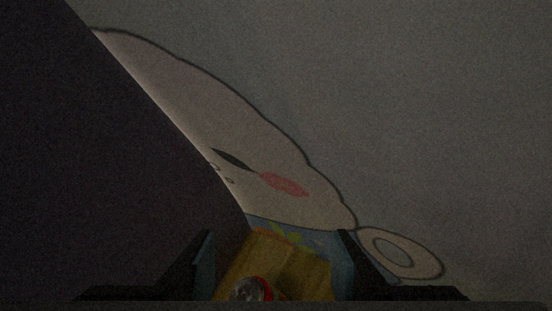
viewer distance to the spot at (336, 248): 16cm
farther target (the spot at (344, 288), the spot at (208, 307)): the spot at (344, 288)
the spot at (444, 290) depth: 11cm
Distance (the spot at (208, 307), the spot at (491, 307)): 8cm
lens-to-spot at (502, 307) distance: 9cm
